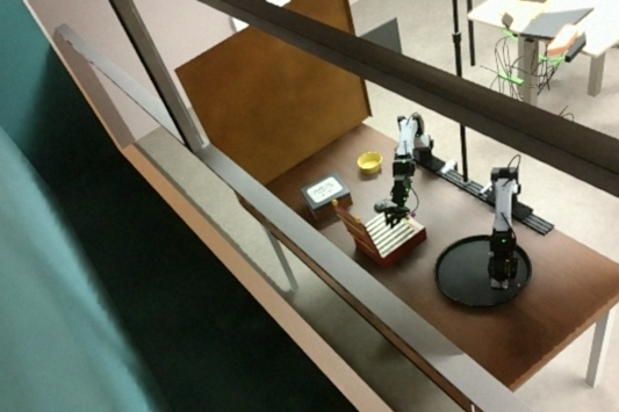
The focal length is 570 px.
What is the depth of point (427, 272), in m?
2.295
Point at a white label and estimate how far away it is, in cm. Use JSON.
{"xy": [324, 187], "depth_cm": 267.3}
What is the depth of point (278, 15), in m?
1.122
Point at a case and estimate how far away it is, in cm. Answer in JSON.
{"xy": [409, 240], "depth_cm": 234.4}
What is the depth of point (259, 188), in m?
2.330
